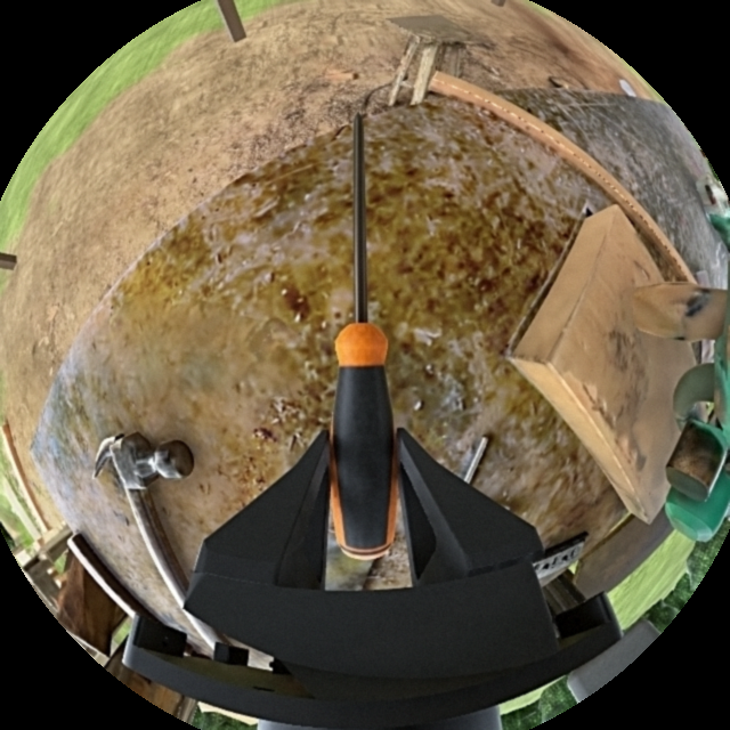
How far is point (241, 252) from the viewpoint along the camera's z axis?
0.526 ft

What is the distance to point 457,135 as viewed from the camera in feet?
0.510

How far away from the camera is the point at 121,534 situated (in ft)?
0.584

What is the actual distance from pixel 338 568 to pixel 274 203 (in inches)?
10.79

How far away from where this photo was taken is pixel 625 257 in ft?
0.409

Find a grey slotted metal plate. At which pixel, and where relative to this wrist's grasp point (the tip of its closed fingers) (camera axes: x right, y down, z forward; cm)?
[542,567], offset (17.7, 16.9, 6.3)

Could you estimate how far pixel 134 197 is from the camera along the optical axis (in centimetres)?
84.2

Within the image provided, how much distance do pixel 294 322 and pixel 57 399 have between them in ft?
0.982

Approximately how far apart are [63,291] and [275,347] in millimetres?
1878

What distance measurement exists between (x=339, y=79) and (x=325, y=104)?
0.743ft

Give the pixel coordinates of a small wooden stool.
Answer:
(423, 81)

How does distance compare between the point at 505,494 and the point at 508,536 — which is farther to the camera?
the point at 505,494

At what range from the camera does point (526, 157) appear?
15.8 centimetres

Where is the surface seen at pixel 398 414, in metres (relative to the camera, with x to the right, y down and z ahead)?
(0.021, 0.032, 0.173)

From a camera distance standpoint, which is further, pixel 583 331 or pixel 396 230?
pixel 396 230

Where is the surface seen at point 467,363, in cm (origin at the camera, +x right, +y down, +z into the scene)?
(6.6, -0.1, 17.1)

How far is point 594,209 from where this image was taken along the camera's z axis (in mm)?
163

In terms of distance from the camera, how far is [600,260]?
12.5 cm

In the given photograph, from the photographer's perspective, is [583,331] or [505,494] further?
[505,494]
